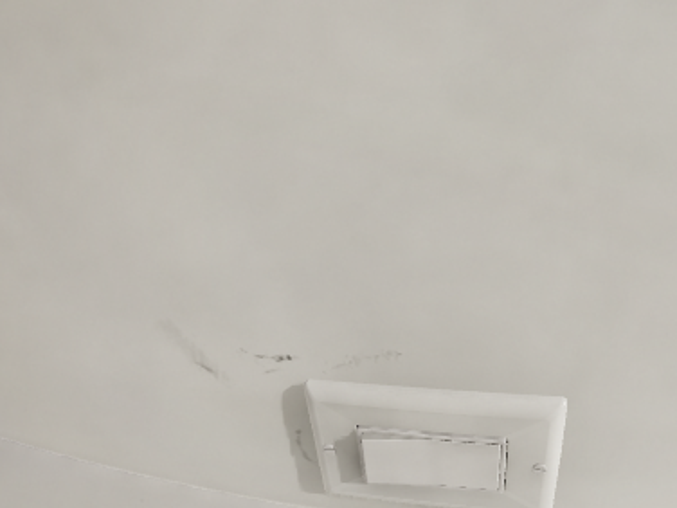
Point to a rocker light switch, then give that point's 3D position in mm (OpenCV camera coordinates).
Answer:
(433,467), at (42, 94, 240)

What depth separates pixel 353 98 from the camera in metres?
0.20

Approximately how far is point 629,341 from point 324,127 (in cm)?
13.9

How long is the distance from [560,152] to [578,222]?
0.03 m

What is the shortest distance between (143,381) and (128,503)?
0.279 ft

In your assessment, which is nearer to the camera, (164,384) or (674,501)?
(674,501)

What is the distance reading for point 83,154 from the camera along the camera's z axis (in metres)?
0.24

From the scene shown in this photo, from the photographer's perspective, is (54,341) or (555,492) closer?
(555,492)

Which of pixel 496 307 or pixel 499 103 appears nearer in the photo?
pixel 499 103

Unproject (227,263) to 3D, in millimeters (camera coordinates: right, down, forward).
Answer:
(-47, 4, 241)

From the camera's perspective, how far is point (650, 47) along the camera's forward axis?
157 millimetres

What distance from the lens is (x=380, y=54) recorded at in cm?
18.7

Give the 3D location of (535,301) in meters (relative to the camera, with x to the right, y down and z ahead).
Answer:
(0.073, 0.017, 0.204)

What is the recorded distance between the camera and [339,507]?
284mm

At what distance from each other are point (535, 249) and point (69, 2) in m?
0.21

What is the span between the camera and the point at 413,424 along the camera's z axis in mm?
236

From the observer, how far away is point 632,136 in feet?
0.56

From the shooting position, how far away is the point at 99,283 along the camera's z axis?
0.887ft
